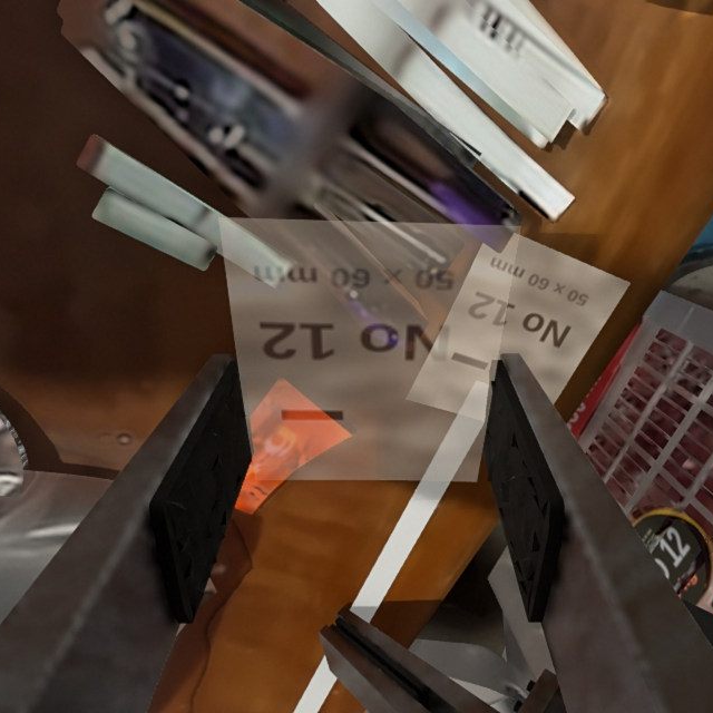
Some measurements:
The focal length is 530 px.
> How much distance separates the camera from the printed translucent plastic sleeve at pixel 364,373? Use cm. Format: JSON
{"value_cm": 10.4}
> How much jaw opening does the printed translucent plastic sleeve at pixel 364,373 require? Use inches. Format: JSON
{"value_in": 2.0}
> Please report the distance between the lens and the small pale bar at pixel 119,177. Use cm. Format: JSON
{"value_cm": 12.8}
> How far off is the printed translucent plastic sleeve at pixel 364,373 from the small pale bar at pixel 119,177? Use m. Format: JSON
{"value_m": 0.079}
